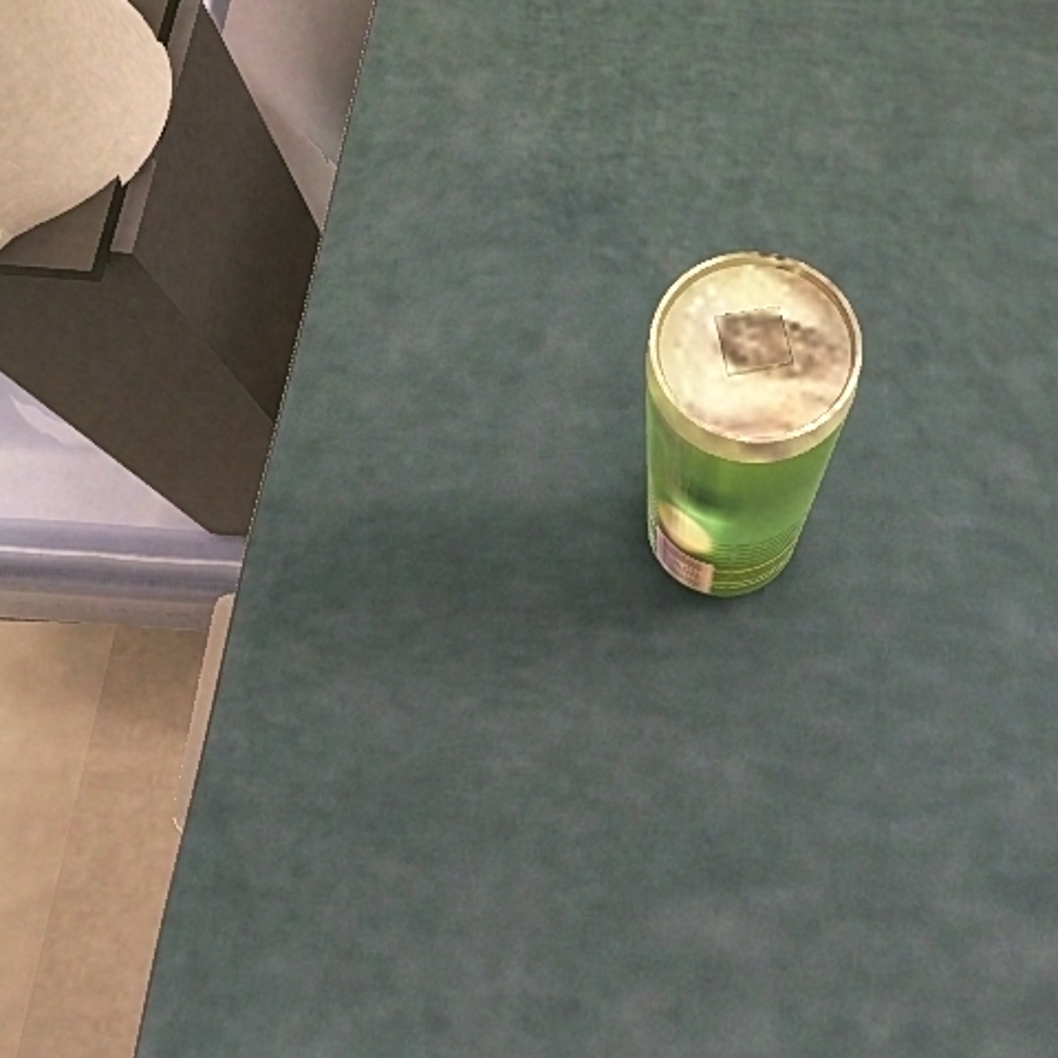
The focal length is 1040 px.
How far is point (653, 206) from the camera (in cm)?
45.7
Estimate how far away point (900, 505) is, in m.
0.41
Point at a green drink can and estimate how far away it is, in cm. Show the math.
Position in the image: (770, 349)
Opposite edges: (645, 424), (843, 424)
Size in the image = 843 − 645 = 198 px
Actual size ≈ 5.7 cm
Distance = focal length × actual size ÷ size in the image = 1040 × 5.7 ÷ 198 = 29.9 cm
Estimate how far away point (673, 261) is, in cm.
44.8
